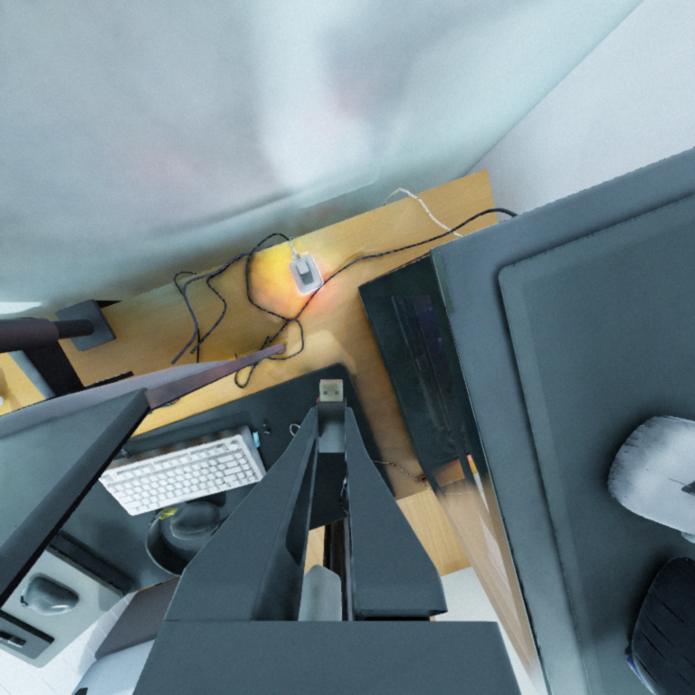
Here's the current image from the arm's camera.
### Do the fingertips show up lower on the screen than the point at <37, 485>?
no

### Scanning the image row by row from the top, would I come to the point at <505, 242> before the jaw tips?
yes

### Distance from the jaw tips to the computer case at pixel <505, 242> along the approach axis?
around 4.2 cm

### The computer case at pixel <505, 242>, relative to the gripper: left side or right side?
right

